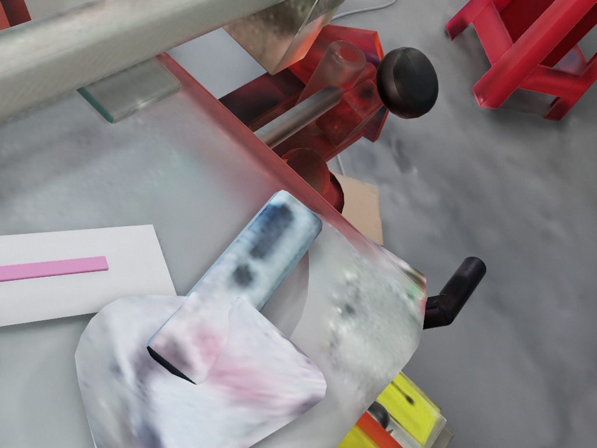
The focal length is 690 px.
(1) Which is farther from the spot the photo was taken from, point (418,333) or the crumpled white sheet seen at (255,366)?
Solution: Point (418,333).
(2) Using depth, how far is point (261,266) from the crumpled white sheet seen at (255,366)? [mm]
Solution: ~38 millimetres.
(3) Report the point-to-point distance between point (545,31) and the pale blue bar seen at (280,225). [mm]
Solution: ~1642 millimetres.
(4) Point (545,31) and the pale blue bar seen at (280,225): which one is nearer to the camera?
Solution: The pale blue bar seen at (280,225).
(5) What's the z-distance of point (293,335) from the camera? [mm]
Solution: ~234 millimetres.
